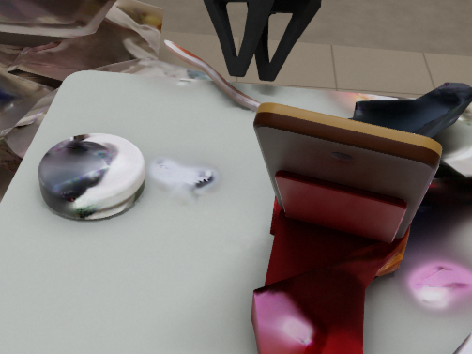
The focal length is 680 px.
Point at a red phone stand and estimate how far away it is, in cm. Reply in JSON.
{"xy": [292, 327], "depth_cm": 38.1}
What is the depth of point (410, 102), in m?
0.523
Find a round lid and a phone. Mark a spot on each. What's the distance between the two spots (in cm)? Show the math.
Round lid: pixel (110, 165), depth ≈ 46.9 cm
Phone: pixel (328, 148), depth ≈ 28.6 cm
Offset in the image plane ≈ 12.9 cm
Depth offset = 46.9 − 28.6 = 18.3 cm
Distance = √(offset in the image plane² + depth offset²) = √(12.9² + 18.3²) = 22.4 cm
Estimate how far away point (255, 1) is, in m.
0.516
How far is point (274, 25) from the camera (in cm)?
239.0
